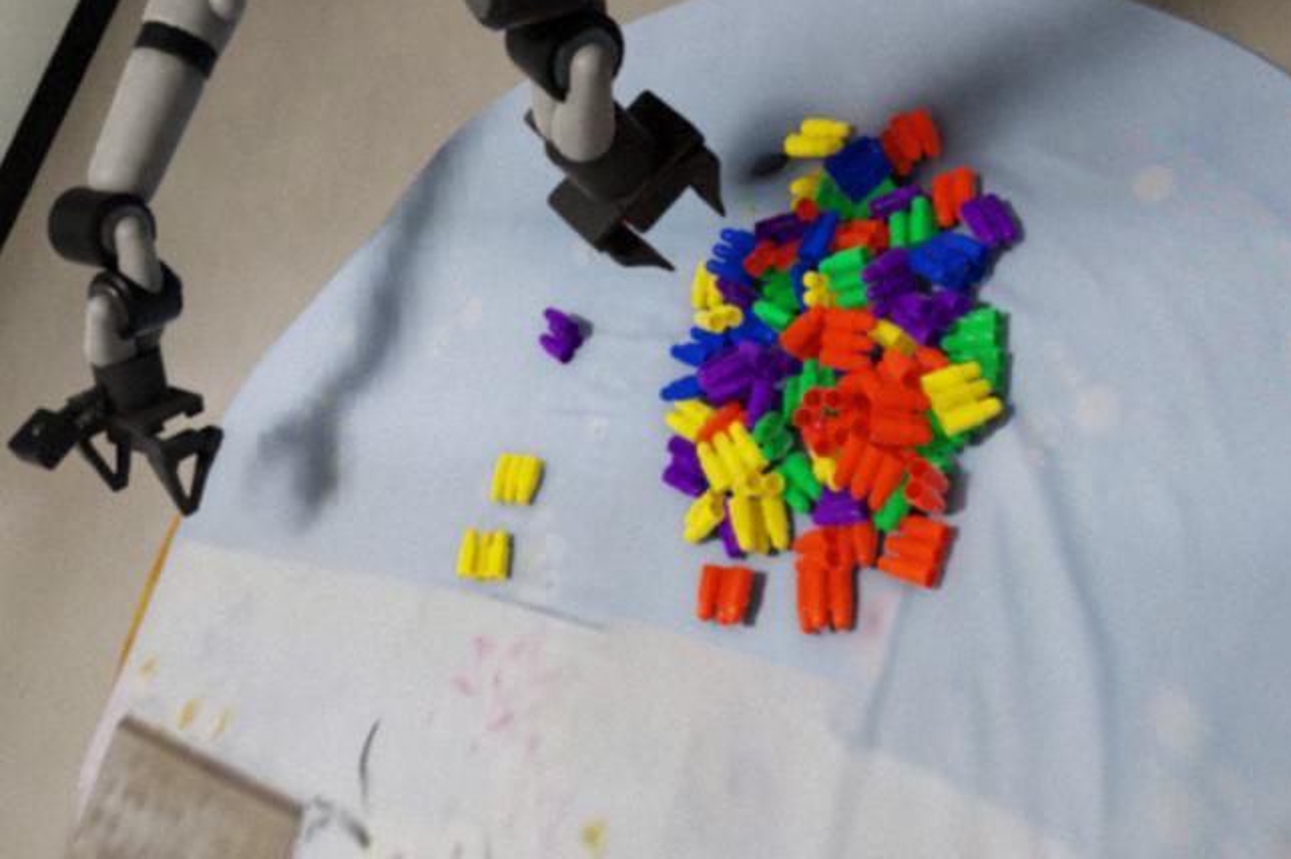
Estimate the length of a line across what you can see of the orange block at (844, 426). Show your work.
Real size ≈ 4.3 cm
Edges: (807, 446), (865, 415)
Size in pixels = sqrt((865 - 807)^2 + (446 - 415)^2) = 66 px
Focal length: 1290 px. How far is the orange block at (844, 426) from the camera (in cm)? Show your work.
Distance = focal length * real size / size in pixels = 1290 * 4.3 / 66 = 84.0 cm
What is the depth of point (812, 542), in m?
0.857
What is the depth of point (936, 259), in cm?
87.0
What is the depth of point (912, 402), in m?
0.834
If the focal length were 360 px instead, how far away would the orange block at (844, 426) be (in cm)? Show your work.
Distance = focal length * real size / size in pixels = 360 * 4.3 / 66 = 23.5 cm
